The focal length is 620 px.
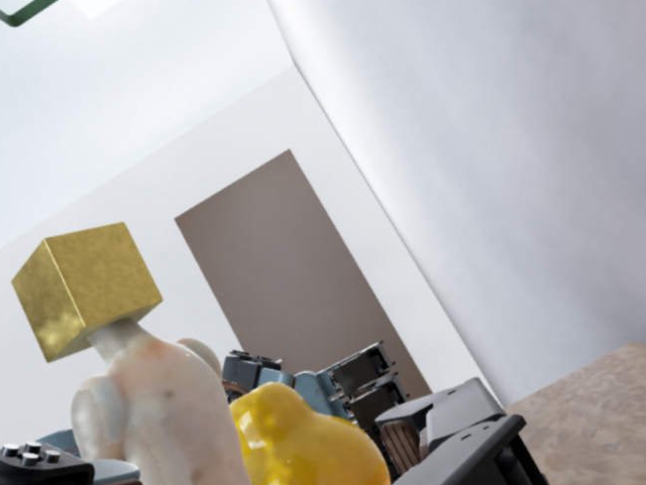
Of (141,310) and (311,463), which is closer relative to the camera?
(141,310)

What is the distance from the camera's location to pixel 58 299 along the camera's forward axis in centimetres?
27.2

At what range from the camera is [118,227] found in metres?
0.301

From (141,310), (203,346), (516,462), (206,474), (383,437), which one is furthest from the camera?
(203,346)

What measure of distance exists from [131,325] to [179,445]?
0.196ft

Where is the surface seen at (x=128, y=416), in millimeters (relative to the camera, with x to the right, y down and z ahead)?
(-81, 72, 254)

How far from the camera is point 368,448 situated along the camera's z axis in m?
0.358

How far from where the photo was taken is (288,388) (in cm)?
37.3

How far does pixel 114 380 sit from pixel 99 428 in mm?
22

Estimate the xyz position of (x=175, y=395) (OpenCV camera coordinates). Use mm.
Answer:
(-65, 67, 270)

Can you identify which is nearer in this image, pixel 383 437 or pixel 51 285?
pixel 383 437

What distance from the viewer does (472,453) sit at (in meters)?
0.108

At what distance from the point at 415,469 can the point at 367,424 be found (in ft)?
1.094

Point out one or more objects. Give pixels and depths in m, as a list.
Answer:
- white statuette (78, 273): 0.273 m

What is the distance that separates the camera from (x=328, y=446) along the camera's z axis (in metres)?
0.343

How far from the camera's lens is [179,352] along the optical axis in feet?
0.958

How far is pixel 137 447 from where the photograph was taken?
0.253m
